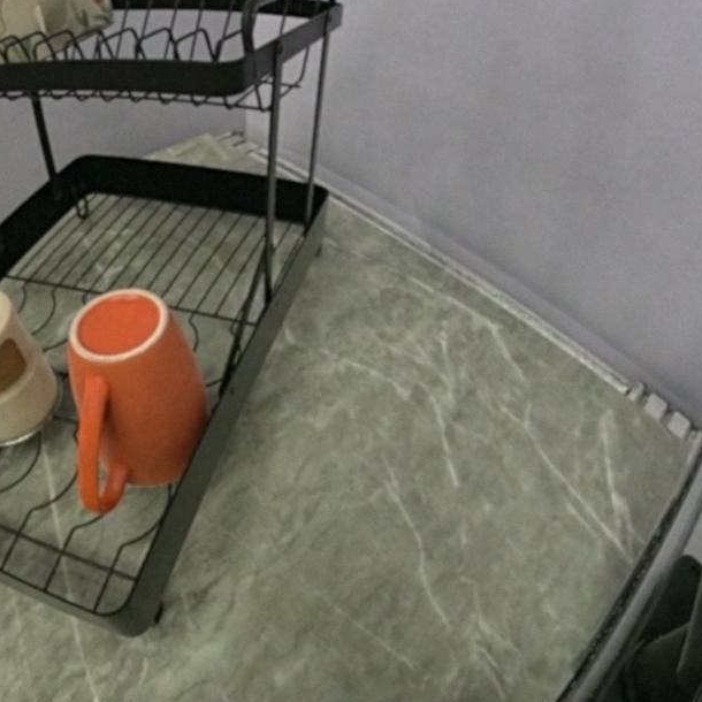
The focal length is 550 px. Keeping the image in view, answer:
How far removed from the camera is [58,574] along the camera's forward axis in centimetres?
29.7

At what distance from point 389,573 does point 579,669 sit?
15.2 cm

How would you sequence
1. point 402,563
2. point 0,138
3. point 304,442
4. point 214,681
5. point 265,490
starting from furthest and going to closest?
point 0,138
point 304,442
point 265,490
point 402,563
point 214,681

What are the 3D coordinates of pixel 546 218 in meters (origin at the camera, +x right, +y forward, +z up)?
(0.195, 0.522, 0.139)

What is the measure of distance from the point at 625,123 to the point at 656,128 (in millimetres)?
29

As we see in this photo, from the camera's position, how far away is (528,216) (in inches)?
21.16

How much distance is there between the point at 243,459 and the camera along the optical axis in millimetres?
372

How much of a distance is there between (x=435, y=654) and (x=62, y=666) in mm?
229

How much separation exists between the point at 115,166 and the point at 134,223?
2.63 inches

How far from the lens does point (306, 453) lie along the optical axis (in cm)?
38.0

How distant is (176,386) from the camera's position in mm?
284

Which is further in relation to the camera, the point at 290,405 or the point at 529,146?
the point at 529,146

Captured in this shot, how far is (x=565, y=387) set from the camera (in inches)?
17.70

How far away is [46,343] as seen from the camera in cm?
42.9

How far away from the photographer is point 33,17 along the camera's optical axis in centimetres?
27.2

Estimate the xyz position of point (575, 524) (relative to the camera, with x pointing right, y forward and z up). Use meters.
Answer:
(0.163, 0.359, -0.123)

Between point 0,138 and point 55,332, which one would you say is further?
point 0,138
